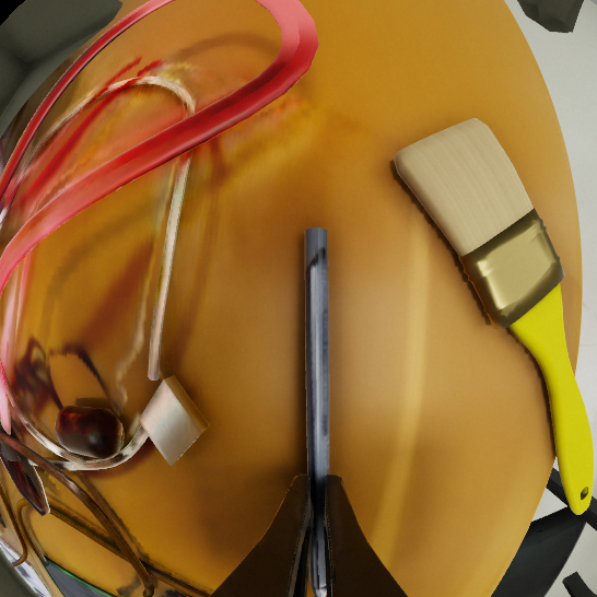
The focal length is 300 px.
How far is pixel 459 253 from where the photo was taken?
0.081 meters

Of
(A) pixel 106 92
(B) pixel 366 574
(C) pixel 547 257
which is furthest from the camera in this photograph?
(A) pixel 106 92

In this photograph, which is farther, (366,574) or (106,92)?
(106,92)

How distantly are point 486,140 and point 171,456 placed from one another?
15.1 centimetres

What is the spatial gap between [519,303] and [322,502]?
9.1cm

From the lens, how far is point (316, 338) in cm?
8.5

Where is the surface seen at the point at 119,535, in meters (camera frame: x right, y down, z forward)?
(-0.088, 0.110, 0.090)

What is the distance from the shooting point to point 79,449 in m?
0.082

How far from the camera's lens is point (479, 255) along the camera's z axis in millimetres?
77

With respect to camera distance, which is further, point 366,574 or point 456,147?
point 456,147

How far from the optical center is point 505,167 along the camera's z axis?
0.244 ft

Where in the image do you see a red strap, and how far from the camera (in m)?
(123, 171), 0.059 m

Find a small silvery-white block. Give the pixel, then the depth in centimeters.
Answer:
(167, 413), 8.7 centimeters

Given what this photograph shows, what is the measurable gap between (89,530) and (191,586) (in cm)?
6.3

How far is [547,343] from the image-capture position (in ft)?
0.248

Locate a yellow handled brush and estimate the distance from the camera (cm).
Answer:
[463,156], 7.5 cm

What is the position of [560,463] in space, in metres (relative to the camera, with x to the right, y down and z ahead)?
(0.111, 0.070, 0.076)

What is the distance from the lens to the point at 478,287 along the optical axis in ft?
0.263

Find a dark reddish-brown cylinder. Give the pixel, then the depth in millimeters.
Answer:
(107, 437), 84 millimeters

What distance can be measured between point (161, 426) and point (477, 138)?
143 millimetres

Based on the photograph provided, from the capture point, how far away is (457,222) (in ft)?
0.253
